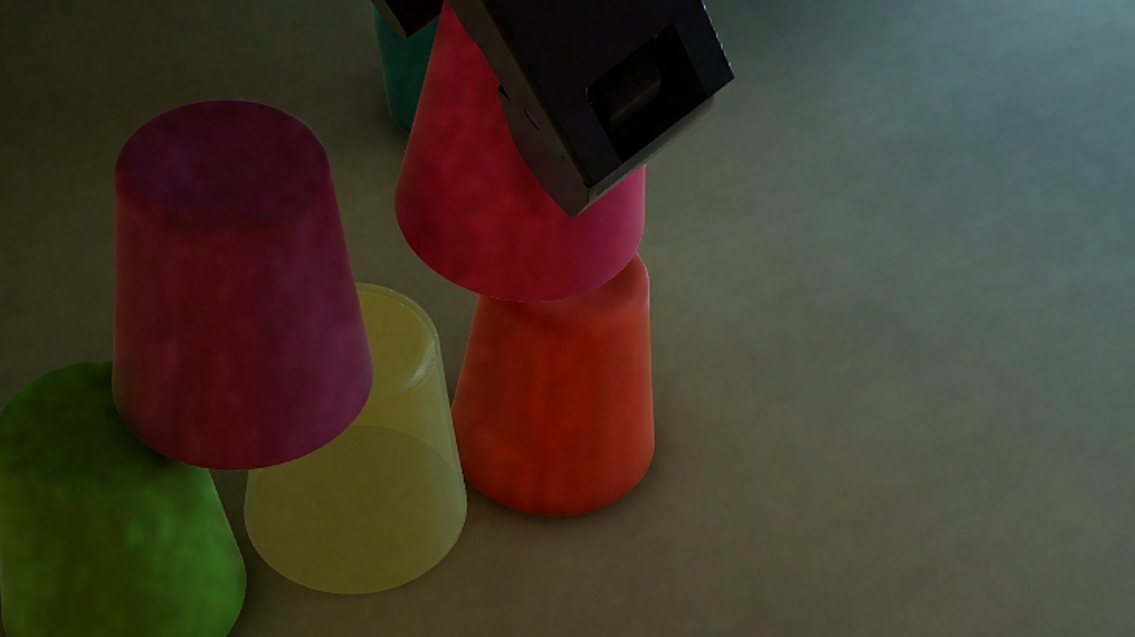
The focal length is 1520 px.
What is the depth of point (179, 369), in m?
0.408
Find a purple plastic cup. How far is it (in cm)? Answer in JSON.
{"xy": [202, 278], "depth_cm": 38.8}
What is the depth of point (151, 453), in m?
0.431
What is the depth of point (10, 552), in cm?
44.5
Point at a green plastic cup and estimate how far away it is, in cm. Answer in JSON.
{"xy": [109, 513], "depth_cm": 42.5}
